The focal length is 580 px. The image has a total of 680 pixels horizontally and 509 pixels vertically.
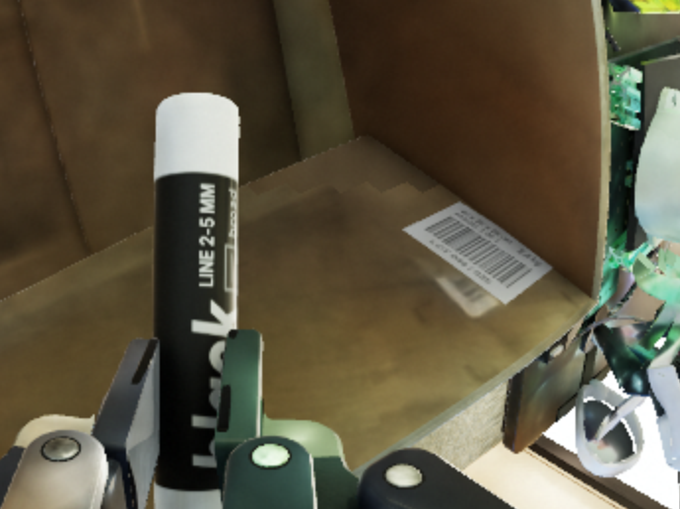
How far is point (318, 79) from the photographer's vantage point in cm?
38.4

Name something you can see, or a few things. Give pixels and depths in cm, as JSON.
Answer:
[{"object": "black marker", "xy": [196, 348], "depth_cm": 10.8}]

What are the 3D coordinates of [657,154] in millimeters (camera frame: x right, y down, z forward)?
(340, -99, 552)

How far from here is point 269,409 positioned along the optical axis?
0.22 metres

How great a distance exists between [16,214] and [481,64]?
0.948ft

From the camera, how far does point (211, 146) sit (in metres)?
0.12

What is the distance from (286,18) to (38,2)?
17.2cm

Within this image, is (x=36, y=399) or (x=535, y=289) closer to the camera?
(x=36, y=399)

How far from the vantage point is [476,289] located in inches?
10.72

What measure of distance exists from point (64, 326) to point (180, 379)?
162 millimetres

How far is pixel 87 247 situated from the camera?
36.4 cm

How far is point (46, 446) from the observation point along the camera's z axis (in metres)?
0.07

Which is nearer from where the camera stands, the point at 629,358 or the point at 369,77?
the point at 369,77

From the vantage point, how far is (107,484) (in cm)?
7.4

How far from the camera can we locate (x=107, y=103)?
0.34 m

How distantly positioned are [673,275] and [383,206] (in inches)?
16.18

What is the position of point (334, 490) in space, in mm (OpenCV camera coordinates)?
(0, 34, 79)

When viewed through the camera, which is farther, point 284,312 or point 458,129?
point 458,129
